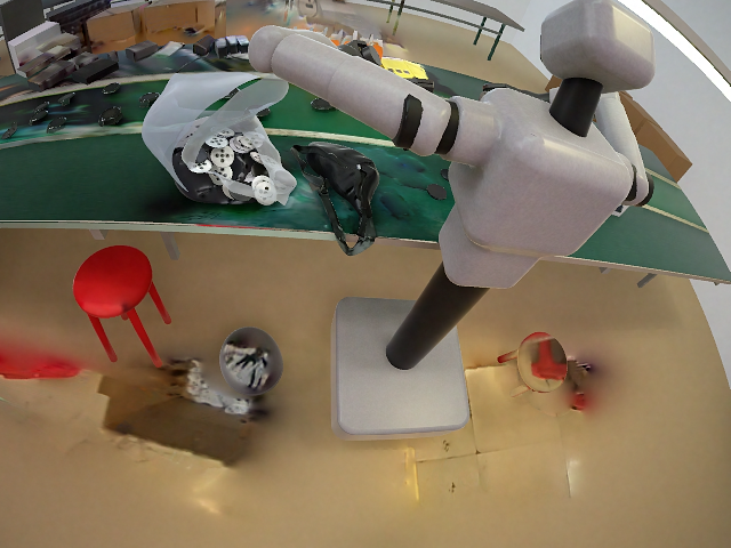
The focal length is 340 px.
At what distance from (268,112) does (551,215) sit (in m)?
0.962

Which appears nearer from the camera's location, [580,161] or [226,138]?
[580,161]

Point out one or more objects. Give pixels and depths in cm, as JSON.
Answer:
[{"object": "black bag", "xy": [346, 166], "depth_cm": 88.3}]

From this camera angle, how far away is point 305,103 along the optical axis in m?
1.148

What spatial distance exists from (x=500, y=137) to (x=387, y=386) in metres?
0.914

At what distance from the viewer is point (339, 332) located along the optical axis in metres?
1.206

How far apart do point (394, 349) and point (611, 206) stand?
2.654 feet

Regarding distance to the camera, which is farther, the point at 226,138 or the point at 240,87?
the point at 240,87

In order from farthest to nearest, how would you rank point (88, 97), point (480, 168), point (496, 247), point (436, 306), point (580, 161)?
1. point (88, 97)
2. point (436, 306)
3. point (496, 247)
4. point (480, 168)
5. point (580, 161)

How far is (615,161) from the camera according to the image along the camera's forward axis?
413 mm

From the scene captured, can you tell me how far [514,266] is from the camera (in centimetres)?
62.7

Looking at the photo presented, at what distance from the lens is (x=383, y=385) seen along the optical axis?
1127 millimetres

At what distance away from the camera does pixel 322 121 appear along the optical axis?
1.095m

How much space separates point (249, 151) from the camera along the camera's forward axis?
2.860ft

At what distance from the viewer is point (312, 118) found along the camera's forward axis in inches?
43.19

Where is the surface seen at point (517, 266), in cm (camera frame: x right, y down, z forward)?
(29.7, -1.4, 62.7)

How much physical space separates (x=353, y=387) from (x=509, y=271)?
684mm

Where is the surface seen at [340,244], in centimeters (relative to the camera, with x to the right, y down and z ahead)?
(-6.0, -7.1, 84.0)
